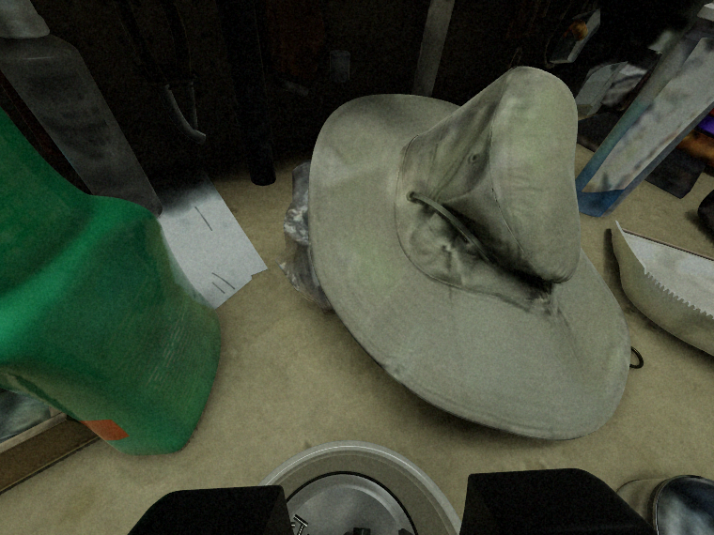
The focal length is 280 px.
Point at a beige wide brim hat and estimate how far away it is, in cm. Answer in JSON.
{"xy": [415, 224], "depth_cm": 24.1}
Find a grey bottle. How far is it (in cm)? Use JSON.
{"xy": [87, 116], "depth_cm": 22.9}
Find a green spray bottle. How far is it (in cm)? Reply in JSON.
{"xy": [118, 297], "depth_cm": 12.5}
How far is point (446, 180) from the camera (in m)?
0.23
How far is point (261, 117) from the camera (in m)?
0.32
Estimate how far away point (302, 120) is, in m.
0.42
